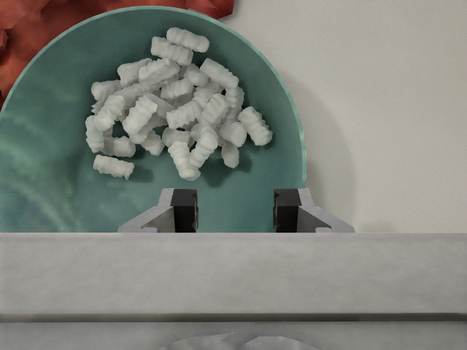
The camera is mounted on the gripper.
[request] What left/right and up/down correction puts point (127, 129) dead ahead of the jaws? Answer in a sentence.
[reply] Lining up the fingers on point (127, 129) means moving them 6.3 cm to the left and 0.1 cm up.
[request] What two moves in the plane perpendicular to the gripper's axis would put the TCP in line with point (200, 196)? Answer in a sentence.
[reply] Aligning the claw with point (200, 196) in the gripper's frame takes 2.2 cm to the left and 4.9 cm down.
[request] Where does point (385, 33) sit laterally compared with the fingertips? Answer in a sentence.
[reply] Taken left-right from the claw, point (385, 33) is located 9.6 cm to the right.
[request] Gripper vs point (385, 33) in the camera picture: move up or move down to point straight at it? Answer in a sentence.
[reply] To point right at point (385, 33), the image-frame shift for the gripper is up.
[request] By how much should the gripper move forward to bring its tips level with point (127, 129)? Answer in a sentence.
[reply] The approach-axis offset between the TCP and point (127, 129) is 8.4 cm.
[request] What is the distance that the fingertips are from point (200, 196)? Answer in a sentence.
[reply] The straight-line distance between the gripper tips and point (200, 196) is 10.7 cm.
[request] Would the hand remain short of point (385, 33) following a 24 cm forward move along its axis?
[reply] no
